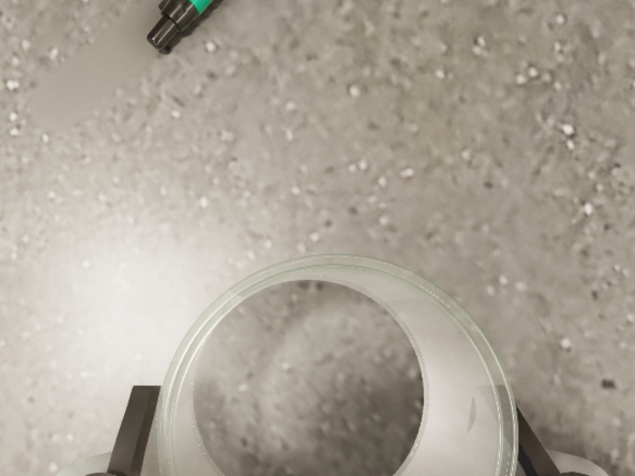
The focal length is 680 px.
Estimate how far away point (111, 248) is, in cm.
23.3
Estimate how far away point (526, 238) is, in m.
0.232
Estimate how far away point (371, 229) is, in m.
0.232
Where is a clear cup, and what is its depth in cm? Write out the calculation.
Location: (389, 459)
Opposite edges: (155, 426), (517, 416)
Span in pixels = √((517 - 155)² + (426 - 416)²) = 362 px
True span ≈ 7.4 cm
Depth = focal length · true span / span in pixels = 680 · 7.4 / 362 = 13.9 cm
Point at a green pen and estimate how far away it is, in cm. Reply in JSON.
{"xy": [173, 21], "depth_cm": 22.7}
